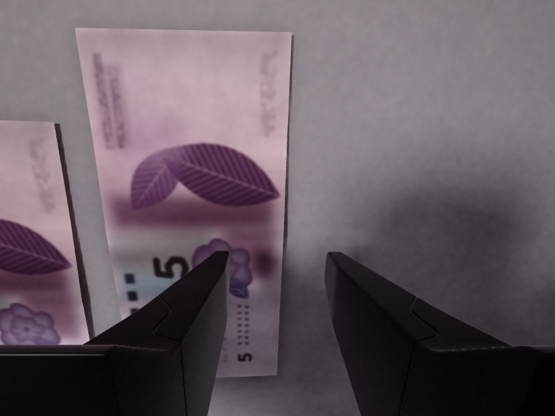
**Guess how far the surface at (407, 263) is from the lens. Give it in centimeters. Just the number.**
14.7

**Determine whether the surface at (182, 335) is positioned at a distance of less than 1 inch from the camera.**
no

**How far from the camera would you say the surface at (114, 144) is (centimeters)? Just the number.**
11.6

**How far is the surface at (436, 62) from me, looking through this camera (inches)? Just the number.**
4.7

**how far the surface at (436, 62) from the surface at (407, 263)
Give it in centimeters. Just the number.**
7.4

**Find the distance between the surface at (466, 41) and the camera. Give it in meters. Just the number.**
0.119

